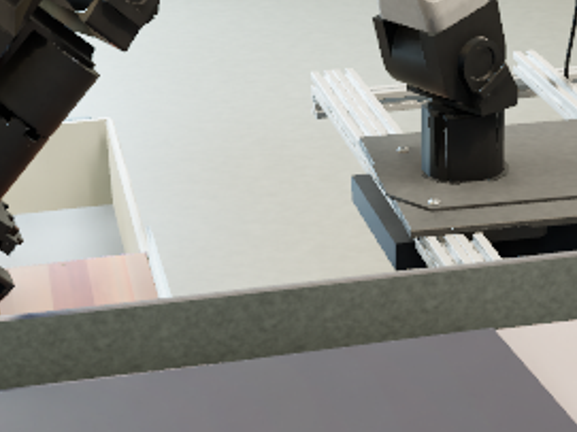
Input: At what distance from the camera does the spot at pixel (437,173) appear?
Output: 117.9 centimetres
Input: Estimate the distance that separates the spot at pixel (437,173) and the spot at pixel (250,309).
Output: 45.4 centimetres
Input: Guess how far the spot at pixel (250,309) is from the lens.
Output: 75.1 centimetres
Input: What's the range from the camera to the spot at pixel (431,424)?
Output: 64.6 centimetres
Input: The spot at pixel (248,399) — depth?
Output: 67.0 centimetres
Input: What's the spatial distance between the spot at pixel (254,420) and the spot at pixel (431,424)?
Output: 7.3 centimetres
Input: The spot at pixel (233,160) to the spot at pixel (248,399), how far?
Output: 229.9 centimetres
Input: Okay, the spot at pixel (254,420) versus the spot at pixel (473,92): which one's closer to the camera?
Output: the spot at pixel (254,420)
